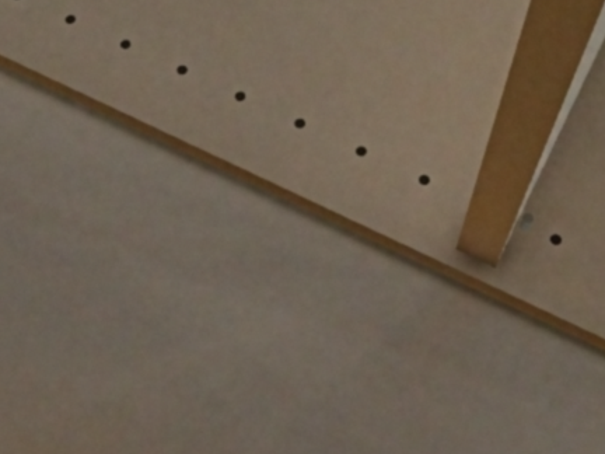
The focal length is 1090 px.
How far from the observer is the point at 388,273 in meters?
0.443

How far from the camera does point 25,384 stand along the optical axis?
0.205 metres

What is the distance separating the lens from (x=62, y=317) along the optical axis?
0.804ft

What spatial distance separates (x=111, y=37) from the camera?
1.736 feet

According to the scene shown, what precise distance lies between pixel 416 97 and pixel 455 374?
205mm

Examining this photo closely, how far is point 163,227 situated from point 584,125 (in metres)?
0.233

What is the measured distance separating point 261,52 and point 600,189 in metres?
0.171

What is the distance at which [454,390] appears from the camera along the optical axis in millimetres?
320

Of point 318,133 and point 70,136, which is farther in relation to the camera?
point 318,133

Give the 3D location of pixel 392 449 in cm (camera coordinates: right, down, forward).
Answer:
(2.1, 5.1, 25.3)

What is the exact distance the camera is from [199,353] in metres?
0.260

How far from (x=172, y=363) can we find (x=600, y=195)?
299 millimetres

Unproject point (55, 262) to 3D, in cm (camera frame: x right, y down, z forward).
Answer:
(-6.3, 0.9, 28.0)

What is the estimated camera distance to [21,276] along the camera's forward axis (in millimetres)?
259

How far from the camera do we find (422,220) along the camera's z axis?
489 mm

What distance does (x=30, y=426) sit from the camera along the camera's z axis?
0.189 meters

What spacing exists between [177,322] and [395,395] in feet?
0.205

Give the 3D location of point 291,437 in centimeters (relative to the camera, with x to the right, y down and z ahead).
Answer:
(-0.2, 4.5, 23.4)

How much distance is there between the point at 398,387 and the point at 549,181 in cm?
22.3
